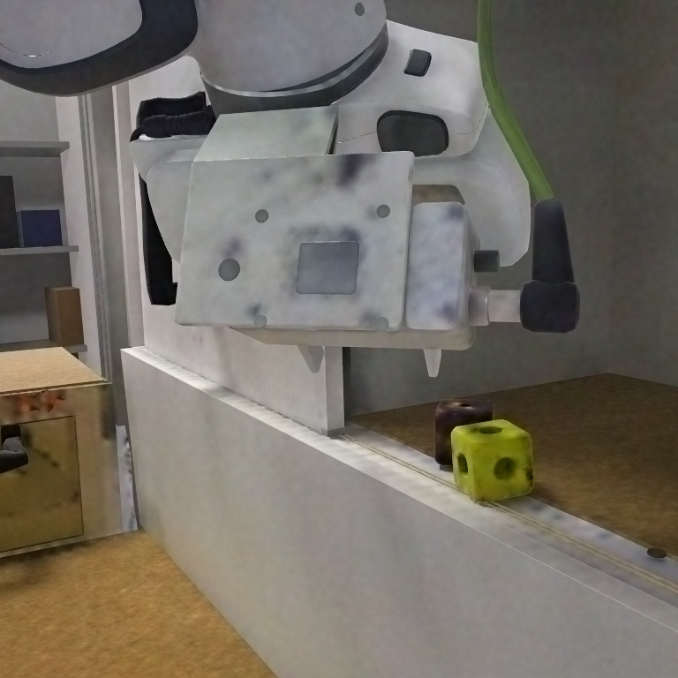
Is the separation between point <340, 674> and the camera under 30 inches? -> Yes
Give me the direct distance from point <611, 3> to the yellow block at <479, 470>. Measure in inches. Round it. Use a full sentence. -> The distance separating point <611, 3> and the yellow block at <479, 470> is roughly 20 inches.
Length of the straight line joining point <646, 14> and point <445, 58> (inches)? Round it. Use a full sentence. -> In the real scene, point <646, 14> and point <445, 58> are separated by 18 inches, point to point.
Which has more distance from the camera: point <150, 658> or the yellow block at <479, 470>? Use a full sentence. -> When the yellow block at <479, 470> and point <150, 658> are compared by camera distance, the farther is point <150, 658>.
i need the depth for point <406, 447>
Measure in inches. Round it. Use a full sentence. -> From where the picture was taken, point <406, 447> is about 22 inches away.
